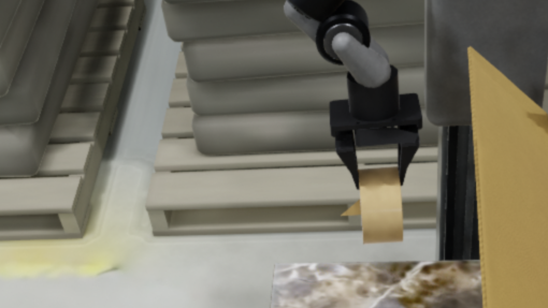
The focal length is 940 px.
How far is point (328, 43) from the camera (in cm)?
98.8
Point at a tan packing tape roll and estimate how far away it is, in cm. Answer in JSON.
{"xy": [386, 190], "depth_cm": 108.7}
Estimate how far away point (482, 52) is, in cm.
129.6
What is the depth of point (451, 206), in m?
1.676
